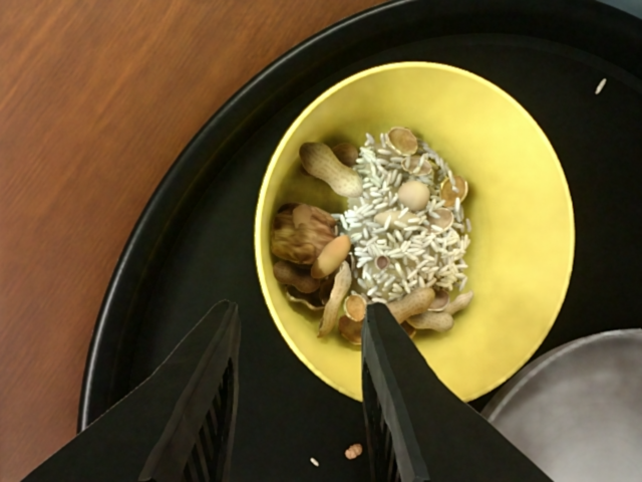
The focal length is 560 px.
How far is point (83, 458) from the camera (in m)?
0.073
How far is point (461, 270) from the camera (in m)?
0.242
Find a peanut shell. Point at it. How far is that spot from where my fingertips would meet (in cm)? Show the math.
Where the fingertips would meet: pixel (301, 321), depth ~ 13.0 cm
Peanut shell: pixel (344, 270), depth ~ 20.8 cm
Ahead = object depth - fingertip depth = 20.8 - 13.0 = 7.8 cm
Right of the fingertips ~ 1.3 cm
Down from the fingertips ~ -0.8 cm
Total distance = sqrt(ahead**2 + right**2 + down**2) = sqrt(7.8**2 + 1.3**2 + (-0.8)**2) = 7.9 cm
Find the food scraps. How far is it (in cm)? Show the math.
Location: (407, 234)
Edges: (383, 197), (428, 246)
Apparent size = sqrt((428 - 383)**2 + (246 - 197)**2) = 67 px
Actual size ~ 2.7 cm
Depth = focal length * actual size / apparent size = 560 * 2.7 / 67 = 22.6 cm
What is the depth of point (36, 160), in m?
0.206
